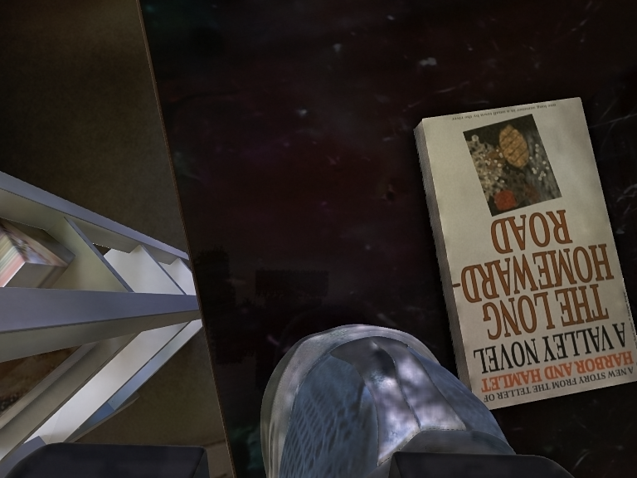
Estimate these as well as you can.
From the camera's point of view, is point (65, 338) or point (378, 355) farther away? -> Comparing point (65, 338) and point (378, 355), the more distant object is point (65, 338).
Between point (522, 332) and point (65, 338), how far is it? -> The vector from point (65, 338) to point (522, 332) has a length of 29.1 cm.
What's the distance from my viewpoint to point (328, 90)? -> Point (328, 90) lies at roughly 26.6 cm from the camera.
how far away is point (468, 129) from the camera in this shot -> From where the picture was taken, point (468, 129) is about 25.1 cm away.
